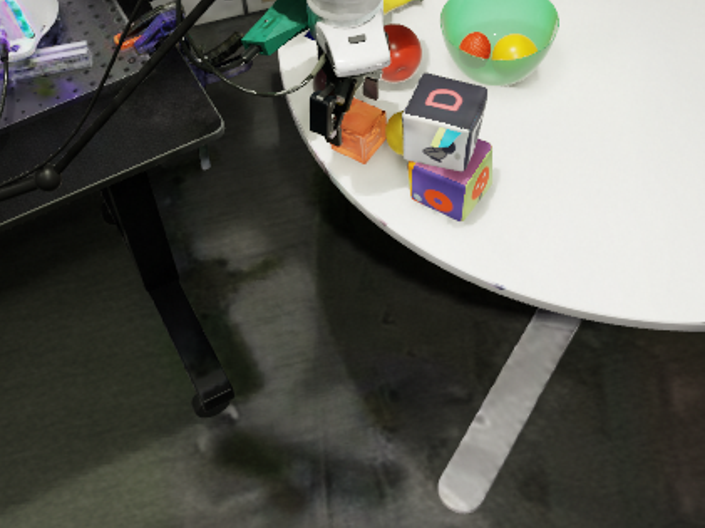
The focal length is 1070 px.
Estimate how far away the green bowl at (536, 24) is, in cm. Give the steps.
Physical size ≈ 14.8 cm
Edges: (442, 33), (557, 33)
Size in pixels = 557 − 442 = 115 px
Depth = focal length × physical size / size in pixels = 1070 × 14.8 / 115 = 137.7 cm
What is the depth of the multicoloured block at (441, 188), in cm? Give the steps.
Physical size ≈ 10.2 cm
Edges: (412, 199), (491, 172)
Size in pixels = √((491 − 412)² + (199 − 172)²) = 83 px
Depth = focal length × physical size / size in pixels = 1070 × 10.2 / 83 = 131.5 cm
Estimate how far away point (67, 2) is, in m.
1.583
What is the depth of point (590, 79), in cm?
143.0
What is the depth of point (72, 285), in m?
2.243
